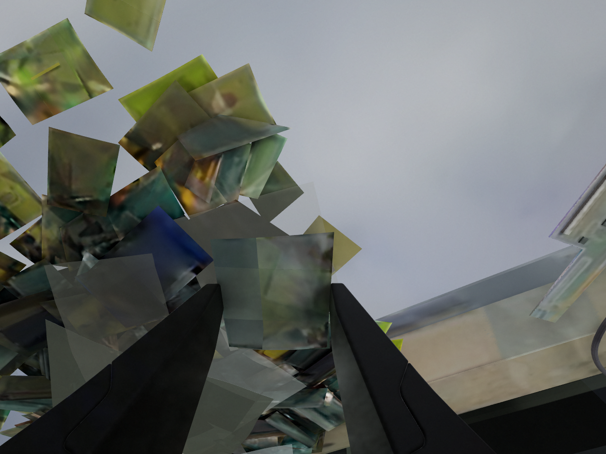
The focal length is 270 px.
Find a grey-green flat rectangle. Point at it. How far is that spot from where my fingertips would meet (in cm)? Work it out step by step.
Where the fingertips would meet: at (271, 295), depth ≈ 9.1 cm
Grey-green flat rectangle: at (277, 317), depth ≈ 9.2 cm
Ahead = object depth - fingertip depth = 9.2 - 9.1 = 0.1 cm
Right of the fingertips ≈ 0.2 cm
Down from the fingertips ≈ 0.8 cm
Distance = sqrt(ahead^2 + right^2 + down^2) = sqrt(0.1^2 + 0.2^2 + 0.8^2) = 0.8 cm
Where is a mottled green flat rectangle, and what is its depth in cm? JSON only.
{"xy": [44, 72], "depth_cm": 11.6}
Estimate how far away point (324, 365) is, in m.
0.170
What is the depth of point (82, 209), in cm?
12.6
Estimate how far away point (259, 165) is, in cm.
12.9
